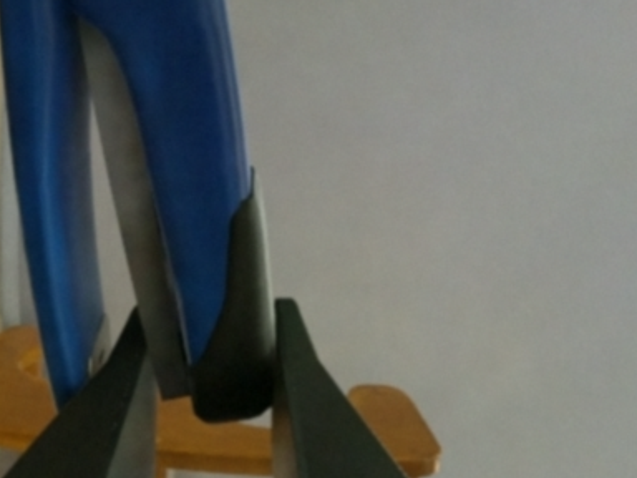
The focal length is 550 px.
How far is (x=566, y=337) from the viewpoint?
0.49 m

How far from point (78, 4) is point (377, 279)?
1.294 ft

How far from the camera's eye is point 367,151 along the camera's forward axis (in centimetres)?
44.6

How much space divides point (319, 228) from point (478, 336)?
173 millimetres

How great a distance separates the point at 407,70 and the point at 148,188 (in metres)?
0.38

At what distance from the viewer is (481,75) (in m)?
0.45

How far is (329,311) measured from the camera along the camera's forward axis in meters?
0.46

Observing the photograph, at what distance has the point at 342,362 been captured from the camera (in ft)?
1.52

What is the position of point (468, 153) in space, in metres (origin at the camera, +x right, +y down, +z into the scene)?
(0.128, -0.073, 0.457)

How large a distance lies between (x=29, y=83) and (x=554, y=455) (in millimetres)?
569

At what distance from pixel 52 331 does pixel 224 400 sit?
0.155 ft

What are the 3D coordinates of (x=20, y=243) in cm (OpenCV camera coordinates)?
(-24.9, 0.1, 41.7)

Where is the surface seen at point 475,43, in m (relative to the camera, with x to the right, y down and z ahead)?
(0.139, -0.168, 0.448)

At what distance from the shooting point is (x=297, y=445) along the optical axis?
0.335 ft

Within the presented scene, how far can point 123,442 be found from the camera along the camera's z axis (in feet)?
0.33

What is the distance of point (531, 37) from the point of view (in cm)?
45.4

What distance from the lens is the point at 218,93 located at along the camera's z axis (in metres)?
0.10
